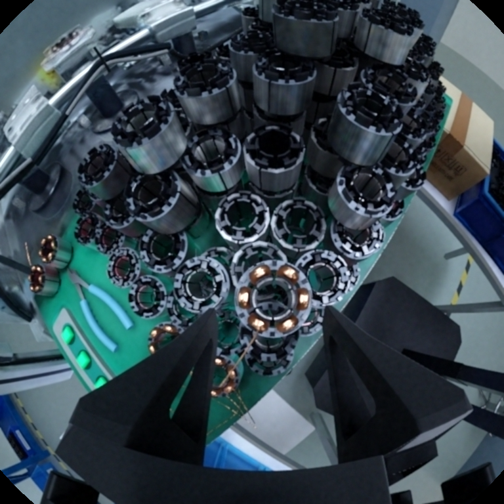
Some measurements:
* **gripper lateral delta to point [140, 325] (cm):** left: 12.1
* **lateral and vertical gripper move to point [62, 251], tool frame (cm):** left: 23.4; down: 1.9
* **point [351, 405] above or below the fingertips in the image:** below
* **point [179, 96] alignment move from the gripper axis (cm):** left: 5.1; up: 10.6
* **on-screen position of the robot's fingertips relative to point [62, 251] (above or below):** below
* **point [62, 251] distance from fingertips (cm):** 25.1
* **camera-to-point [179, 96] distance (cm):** 10.3
